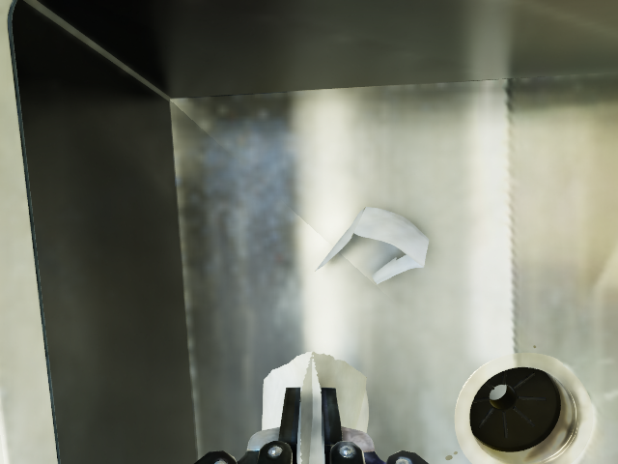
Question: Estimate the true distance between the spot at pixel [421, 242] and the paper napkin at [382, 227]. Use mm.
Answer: ~31 mm.

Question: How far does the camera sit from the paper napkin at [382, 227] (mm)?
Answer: ~245 mm.

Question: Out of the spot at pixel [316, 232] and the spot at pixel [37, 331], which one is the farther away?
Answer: The spot at pixel [316, 232].

